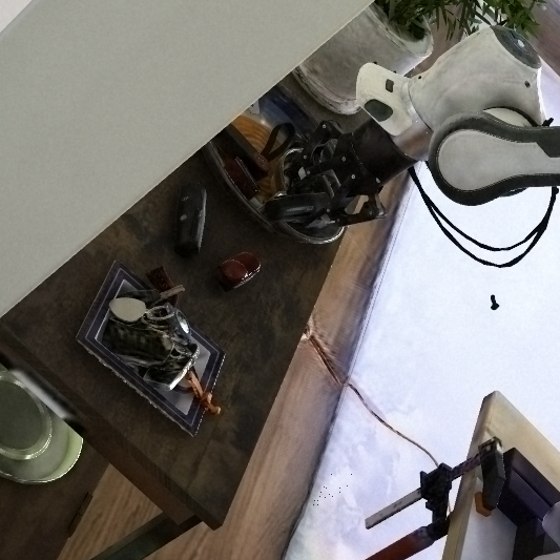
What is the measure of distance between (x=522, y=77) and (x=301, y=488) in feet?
4.874

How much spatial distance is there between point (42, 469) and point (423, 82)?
689 mm

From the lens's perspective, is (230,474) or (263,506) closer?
(230,474)

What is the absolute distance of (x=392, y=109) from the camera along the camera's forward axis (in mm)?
1586

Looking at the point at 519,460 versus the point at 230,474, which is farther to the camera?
the point at 519,460

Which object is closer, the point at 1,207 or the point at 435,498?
the point at 1,207

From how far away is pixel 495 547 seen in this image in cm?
179.6

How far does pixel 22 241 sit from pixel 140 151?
0.114m

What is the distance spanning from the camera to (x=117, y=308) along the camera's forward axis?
1484mm

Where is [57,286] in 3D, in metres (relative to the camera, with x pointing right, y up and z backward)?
(-0.233, -0.006, -1.486)

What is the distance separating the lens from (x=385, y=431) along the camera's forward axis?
3.155 m

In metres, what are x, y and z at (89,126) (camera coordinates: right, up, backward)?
(-0.115, 0.093, -0.854)

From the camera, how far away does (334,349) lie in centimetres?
320.1

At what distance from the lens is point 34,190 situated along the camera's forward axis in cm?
89.0

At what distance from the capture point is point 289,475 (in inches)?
112.11

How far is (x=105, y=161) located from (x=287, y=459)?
6.745 feet

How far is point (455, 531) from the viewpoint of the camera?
178.9 cm
